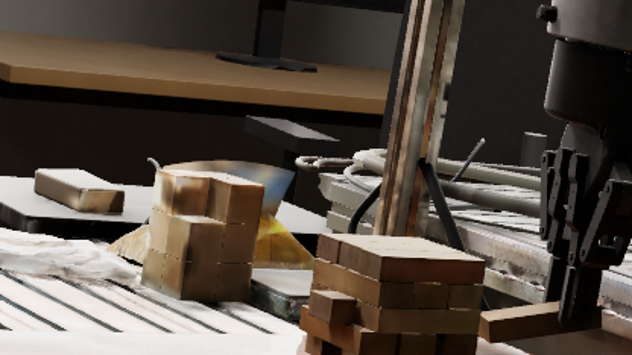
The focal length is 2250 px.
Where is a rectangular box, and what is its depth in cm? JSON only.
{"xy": [96, 193], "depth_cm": 191.8}
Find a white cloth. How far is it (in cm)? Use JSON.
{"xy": [47, 258], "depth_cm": 170.5}
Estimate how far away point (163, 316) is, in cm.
161.0
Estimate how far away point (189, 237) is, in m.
1.663
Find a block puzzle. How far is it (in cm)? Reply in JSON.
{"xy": [189, 252], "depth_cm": 166.6}
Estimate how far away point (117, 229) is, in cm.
190.3
